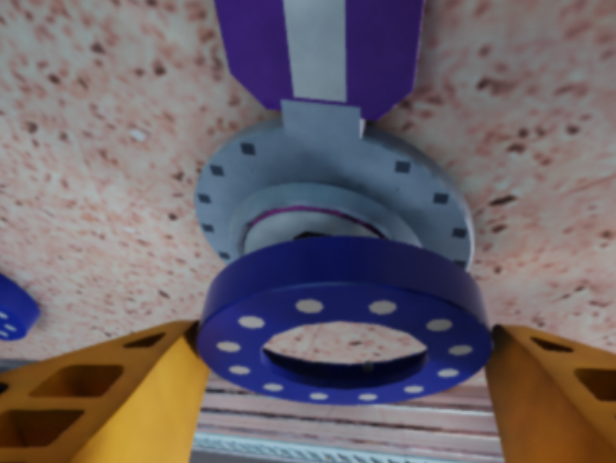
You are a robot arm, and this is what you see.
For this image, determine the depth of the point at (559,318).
11.9 centimetres
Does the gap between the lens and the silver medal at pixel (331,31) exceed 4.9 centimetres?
Yes
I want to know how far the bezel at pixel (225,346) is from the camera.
8.8 centimetres
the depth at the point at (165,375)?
8.1 centimetres
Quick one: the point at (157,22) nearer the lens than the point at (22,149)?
Yes
